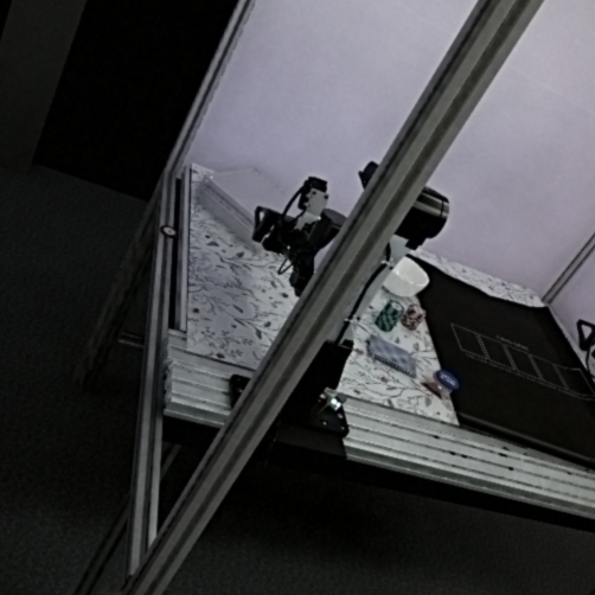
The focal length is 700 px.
### Give me the depth of the surface at (202, 238). Give it in feet. Leave out the unit.
5

### Could you figure out which of the surface at (174, 51) and the surface at (72, 359) is farther away?
surface at (174, 51)

### From where this photo was taken, how far away is the surface at (410, 503) in feet? Leave out the unit.
7

### How far from the surface at (410, 503) is the surface at (174, 51) in feet? Leave out the unit.
6

### Could you estimate how far the surface at (37, 467) is from the camera in feet? Leave out the unit.
6

